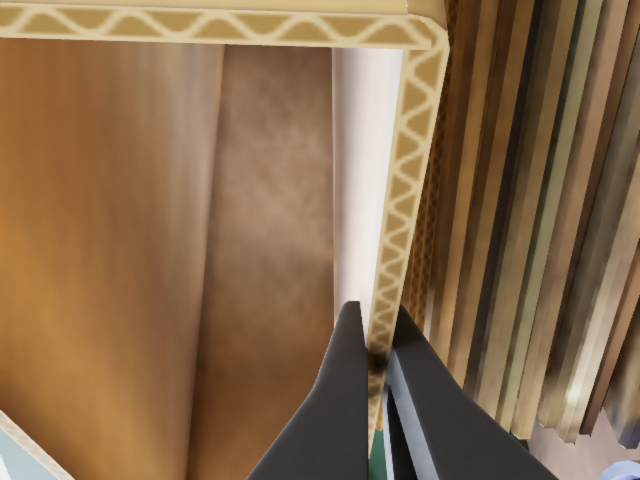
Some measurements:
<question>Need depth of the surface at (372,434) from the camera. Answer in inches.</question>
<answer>6.2 in</answer>
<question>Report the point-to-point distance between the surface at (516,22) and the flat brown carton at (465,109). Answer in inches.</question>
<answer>1.4 in</answer>
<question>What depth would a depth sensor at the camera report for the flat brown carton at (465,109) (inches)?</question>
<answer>10.1 in</answer>
